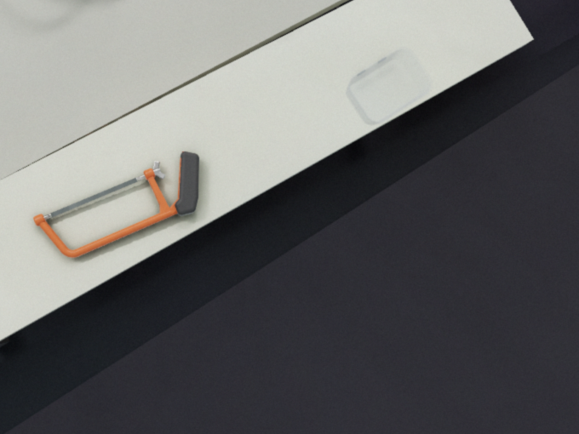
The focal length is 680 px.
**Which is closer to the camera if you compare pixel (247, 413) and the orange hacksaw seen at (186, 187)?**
orange hacksaw seen at (186, 187)

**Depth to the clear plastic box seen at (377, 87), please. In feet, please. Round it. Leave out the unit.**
3

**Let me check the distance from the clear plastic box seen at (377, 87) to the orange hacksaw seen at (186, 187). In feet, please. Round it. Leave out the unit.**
1

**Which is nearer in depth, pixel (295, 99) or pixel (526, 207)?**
pixel (295, 99)

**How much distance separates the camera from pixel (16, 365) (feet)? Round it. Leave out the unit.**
5

